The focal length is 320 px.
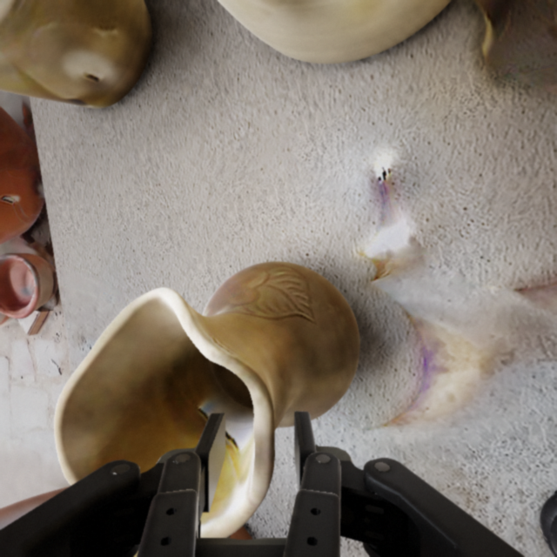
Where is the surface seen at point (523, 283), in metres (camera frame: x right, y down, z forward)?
(0.242, 0.005, 0.320)

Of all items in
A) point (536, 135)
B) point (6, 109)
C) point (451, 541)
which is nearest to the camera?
point (451, 541)

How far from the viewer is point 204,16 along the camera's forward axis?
422mm

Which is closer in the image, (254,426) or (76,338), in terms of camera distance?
(254,426)

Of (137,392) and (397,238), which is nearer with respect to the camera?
(137,392)

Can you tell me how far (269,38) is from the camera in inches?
12.91

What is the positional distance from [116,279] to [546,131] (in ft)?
1.791

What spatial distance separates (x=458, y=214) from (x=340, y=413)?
257mm

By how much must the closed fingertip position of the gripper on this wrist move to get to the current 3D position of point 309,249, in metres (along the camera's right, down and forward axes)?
(0.046, -0.109, 0.232)

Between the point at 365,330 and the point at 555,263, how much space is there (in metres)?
0.191

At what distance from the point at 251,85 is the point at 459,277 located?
33.4 centimetres

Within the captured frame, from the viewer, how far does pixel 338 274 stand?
376 mm

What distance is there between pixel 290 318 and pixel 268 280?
0.155 ft

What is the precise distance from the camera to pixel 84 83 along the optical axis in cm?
39.5

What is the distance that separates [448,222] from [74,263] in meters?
0.526

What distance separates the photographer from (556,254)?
31.1 centimetres

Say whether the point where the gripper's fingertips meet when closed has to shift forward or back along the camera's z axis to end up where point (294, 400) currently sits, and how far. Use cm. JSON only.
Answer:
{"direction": "forward", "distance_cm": 9.0}

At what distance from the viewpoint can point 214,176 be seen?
424mm

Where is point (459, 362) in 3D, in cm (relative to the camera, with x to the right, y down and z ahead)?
(19.0, 8.8, 33.9)

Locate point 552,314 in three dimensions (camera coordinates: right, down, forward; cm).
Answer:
(26.5, 3.5, 31.3)

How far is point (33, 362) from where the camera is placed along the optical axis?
0.860m

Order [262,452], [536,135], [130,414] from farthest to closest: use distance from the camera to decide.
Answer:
[536,135] → [130,414] → [262,452]

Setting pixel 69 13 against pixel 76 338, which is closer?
pixel 69 13

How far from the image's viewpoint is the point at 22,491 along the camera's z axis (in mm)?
887

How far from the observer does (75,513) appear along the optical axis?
0.086 metres

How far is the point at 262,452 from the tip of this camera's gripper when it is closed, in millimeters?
16

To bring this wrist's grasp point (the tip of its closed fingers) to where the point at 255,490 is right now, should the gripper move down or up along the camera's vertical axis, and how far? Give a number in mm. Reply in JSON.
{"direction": "down", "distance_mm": 21}
